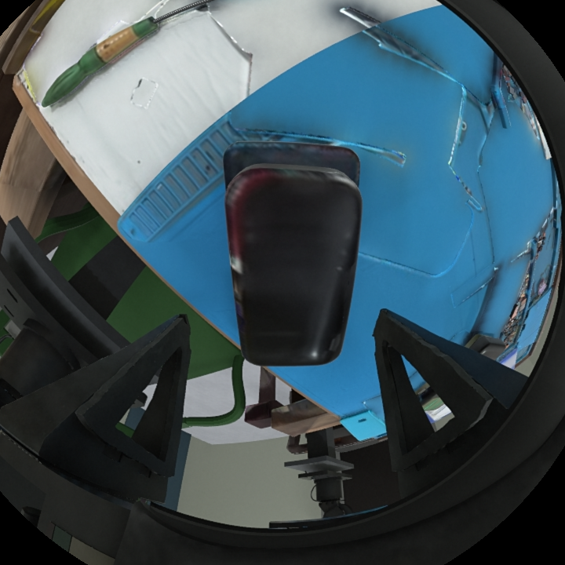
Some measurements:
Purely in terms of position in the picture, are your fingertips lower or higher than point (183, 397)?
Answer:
The fingertips are higher in the picture.
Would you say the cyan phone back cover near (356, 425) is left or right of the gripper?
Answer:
Right, judging by the image.
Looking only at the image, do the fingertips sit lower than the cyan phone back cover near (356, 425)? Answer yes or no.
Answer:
No.
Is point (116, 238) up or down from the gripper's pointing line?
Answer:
Move down.
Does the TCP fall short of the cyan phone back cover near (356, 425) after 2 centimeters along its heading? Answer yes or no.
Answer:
yes
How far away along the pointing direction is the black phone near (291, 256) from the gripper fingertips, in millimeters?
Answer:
About 17 millimeters.
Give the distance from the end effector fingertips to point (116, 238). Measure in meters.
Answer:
Point (116, 238) is 0.259 meters away.
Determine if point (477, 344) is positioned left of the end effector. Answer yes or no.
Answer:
no
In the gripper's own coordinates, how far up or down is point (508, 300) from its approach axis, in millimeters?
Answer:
Shift 42 millimeters down.
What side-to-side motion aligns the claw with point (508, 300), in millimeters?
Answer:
Roughly 246 millimeters to the right for point (508, 300).
